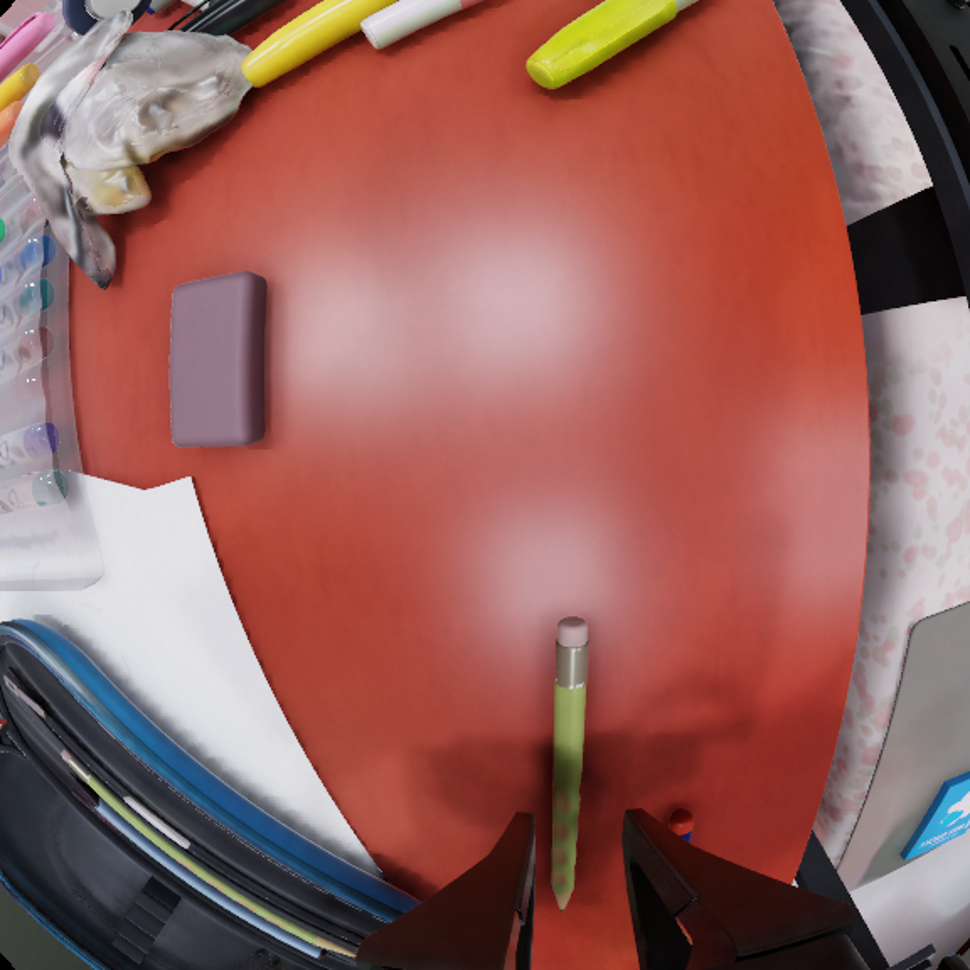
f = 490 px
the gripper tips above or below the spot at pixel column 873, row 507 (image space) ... Below
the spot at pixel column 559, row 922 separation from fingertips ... 78 mm
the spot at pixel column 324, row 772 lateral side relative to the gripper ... Left
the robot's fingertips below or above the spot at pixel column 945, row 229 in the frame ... Below
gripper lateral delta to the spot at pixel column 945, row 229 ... Right 135 mm
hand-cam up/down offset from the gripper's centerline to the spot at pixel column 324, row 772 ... Up 9 mm
